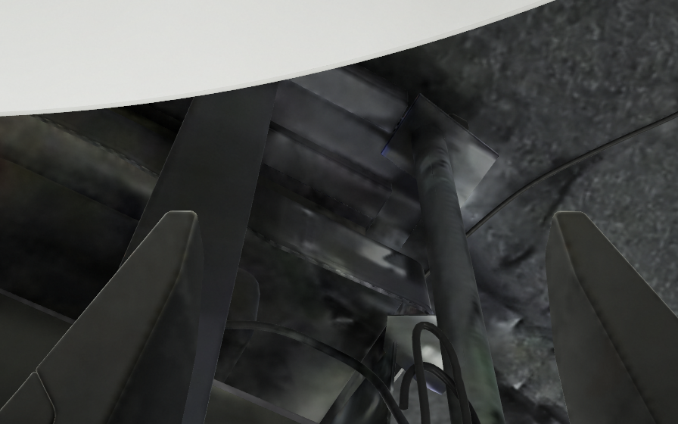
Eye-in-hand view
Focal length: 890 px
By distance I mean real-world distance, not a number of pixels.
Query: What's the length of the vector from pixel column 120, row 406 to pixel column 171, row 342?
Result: 1.7 centimetres
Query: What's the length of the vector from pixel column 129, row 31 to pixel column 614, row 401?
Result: 23.6 centimetres
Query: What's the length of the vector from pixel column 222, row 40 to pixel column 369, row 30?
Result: 5.0 centimetres
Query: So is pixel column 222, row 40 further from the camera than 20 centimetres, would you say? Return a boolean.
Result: True
